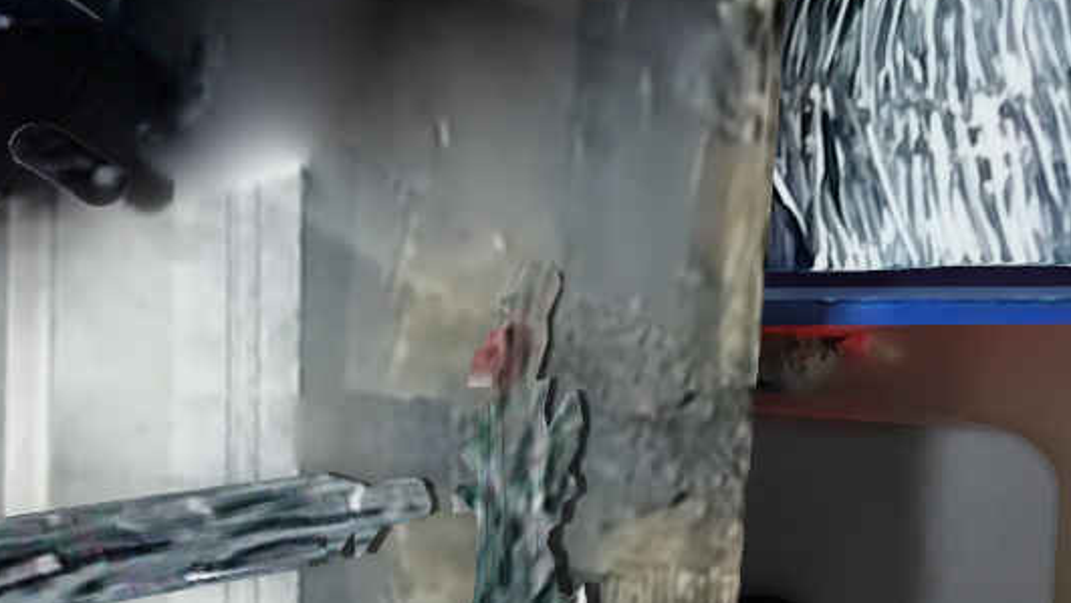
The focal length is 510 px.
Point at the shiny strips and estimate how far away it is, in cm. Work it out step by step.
Location: (829, 93)
Edge pixels: (800, 99), (883, 109)
Apparent span = sqrt((883 - 800)^2 + (109 - 99)^2) = 84 px
True span: about 4.3 cm
Distance from the camera = focal length * true span / apparent span = 510 * 4.3 / 84 = 26.1 cm
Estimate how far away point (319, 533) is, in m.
0.136
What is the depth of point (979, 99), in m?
0.265
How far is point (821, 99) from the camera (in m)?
0.253
